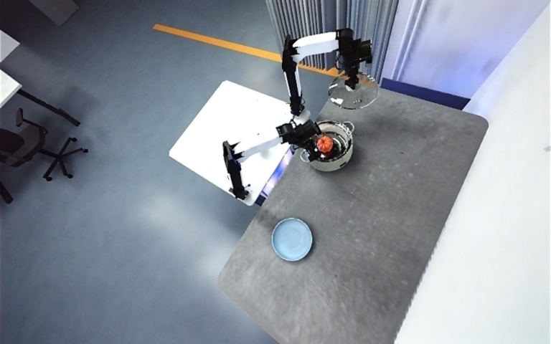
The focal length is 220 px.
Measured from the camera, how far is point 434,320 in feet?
2.138

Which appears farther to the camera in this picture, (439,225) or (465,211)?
(439,225)

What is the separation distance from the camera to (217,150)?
1.368 metres

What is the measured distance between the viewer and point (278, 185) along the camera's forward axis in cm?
119.3

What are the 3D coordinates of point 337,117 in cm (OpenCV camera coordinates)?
(35.9, -31.8, 125.5)

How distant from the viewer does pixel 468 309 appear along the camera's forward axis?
1.754 feet

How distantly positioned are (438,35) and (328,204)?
4.680 ft

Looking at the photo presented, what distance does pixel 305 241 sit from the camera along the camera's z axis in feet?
3.426

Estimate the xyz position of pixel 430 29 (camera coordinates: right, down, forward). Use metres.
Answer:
(1.050, -0.962, 1.464)

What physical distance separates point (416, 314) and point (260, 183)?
0.866 m

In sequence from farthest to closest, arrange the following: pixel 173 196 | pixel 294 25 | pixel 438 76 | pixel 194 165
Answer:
pixel 173 196 → pixel 294 25 → pixel 438 76 → pixel 194 165

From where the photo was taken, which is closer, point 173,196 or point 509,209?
point 509,209

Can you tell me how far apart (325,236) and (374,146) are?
21.00 inches

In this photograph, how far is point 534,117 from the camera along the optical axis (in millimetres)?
688

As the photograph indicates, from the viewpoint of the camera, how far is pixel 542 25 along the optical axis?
40.56 inches

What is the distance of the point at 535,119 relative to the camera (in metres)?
0.676

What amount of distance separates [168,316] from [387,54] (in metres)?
2.856
